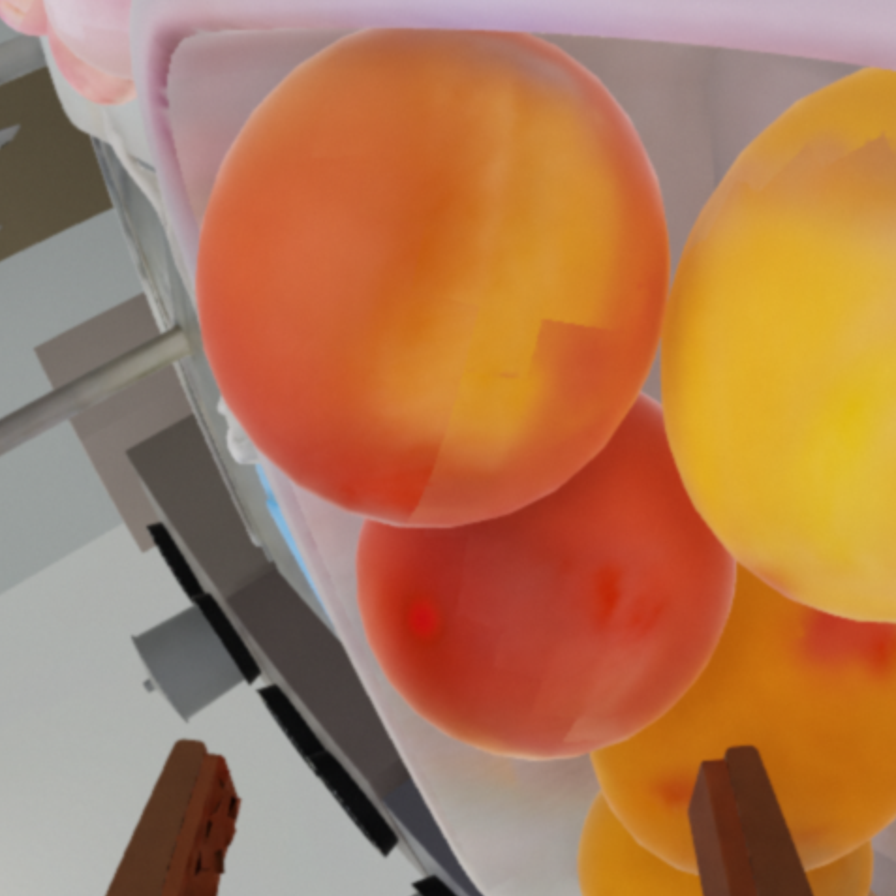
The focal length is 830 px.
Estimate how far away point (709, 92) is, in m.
0.128
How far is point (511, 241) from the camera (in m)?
0.068
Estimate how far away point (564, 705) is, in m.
0.092
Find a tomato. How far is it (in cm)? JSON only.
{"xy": [513, 250], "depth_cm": 6.8}
